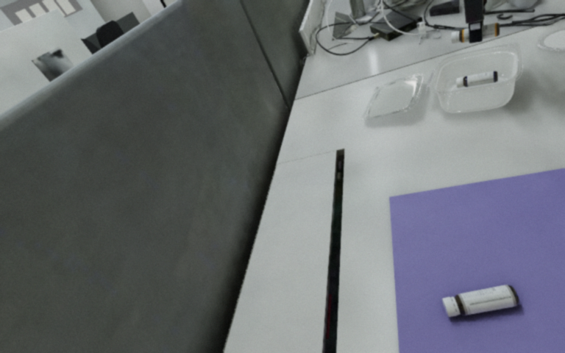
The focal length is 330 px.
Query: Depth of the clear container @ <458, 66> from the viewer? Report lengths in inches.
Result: The clear container @ <458, 66> sits about 30.4 inches away.
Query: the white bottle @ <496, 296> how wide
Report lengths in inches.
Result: I'd say 0.9 inches.
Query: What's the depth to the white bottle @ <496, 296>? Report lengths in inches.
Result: 15.2 inches, roughly.
